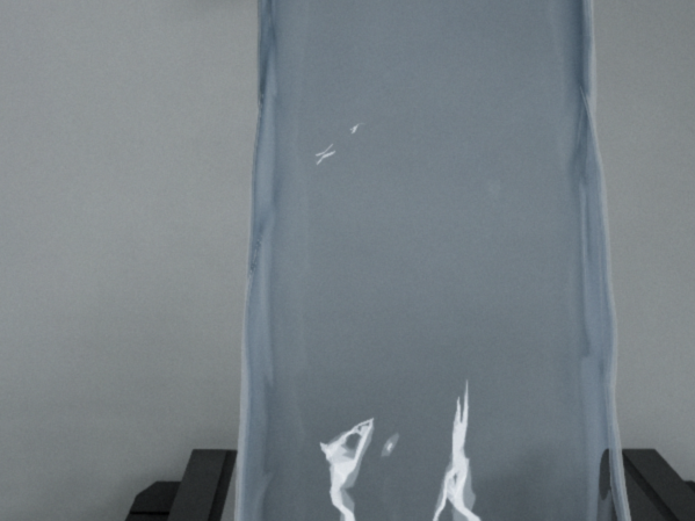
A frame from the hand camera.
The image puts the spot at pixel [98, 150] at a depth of 7.9 in.
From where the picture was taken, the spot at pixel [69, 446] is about 7.2 in away.
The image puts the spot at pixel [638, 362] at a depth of 7.5 in.
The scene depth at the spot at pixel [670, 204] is 7.9 in.
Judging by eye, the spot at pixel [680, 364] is 7.5 in from the camera.
